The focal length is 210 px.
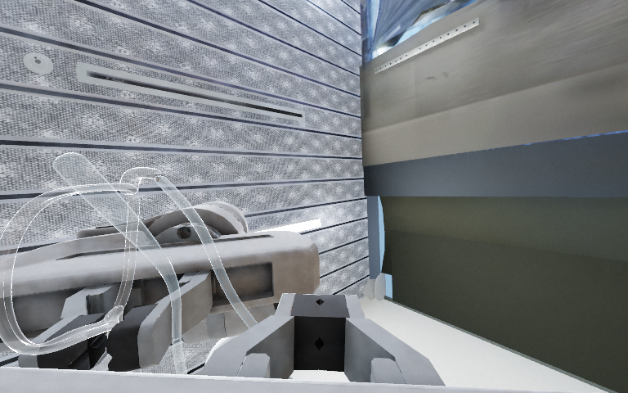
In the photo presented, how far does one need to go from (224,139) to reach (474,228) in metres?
1.76

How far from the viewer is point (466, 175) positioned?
1.46 metres

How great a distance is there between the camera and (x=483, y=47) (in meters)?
1.34

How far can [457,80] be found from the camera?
1459mm

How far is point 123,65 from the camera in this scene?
3.167 ft

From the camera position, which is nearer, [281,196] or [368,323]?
[368,323]

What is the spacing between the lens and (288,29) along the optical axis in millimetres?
1533

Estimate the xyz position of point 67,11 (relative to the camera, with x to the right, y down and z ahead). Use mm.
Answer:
(-994, -747, 857)

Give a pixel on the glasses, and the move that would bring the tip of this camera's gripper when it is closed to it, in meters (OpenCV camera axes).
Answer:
(69, 231), offset (-0.082, -0.035, -0.017)

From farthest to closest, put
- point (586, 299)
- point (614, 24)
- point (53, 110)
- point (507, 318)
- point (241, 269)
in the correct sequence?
1. point (507, 318)
2. point (586, 299)
3. point (614, 24)
4. point (53, 110)
5. point (241, 269)

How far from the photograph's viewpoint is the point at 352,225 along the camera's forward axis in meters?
2.01

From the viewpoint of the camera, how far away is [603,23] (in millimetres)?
1006

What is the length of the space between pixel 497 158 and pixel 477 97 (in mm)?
418

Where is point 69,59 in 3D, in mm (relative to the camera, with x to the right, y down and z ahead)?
(-990, -556, 862)

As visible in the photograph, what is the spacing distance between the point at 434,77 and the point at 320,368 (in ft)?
6.47

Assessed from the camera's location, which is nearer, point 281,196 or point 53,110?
point 53,110

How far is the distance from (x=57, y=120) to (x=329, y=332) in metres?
1.33

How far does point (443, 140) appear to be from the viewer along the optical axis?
1.54m
